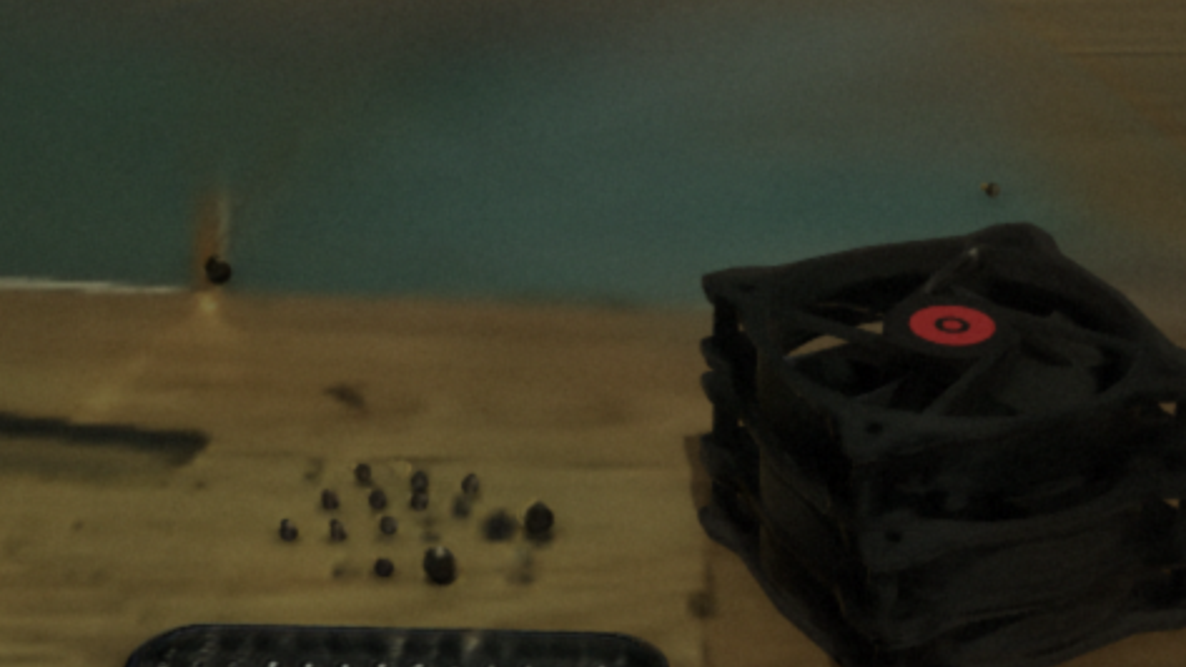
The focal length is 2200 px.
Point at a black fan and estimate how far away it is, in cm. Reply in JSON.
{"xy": [941, 430], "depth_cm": 61.7}
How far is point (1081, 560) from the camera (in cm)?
64.2
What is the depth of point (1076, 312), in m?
0.702
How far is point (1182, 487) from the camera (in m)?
0.642
